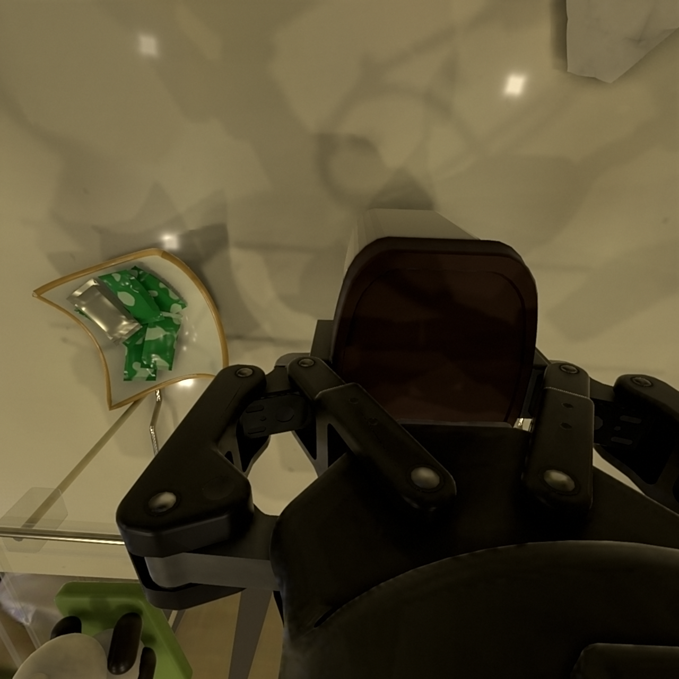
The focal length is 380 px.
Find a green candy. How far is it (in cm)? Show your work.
Pixel: (145, 311)
Endpoints: (113, 272), (156, 321)
Size in the image = sqrt((156 - 113)**2 + (321 - 272)**2) = 65 px
Real size ~ 3.8 cm
Distance from the camera = focal length * real size / size in the image = 380 * 3.8 / 65 = 22.2 cm
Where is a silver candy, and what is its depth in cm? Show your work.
Pixel: (84, 298)
Endpoints: (94, 323), (116, 299)
Size in the image = sqrt((116 - 94)**2 + (323 - 299)**2) = 33 px
Real size ~ 1.9 cm
Distance from the camera = focal length * real size / size in the image = 380 * 1.9 / 33 = 21.9 cm
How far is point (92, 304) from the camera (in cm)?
22.3
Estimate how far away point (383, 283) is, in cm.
11.7
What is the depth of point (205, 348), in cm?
24.7
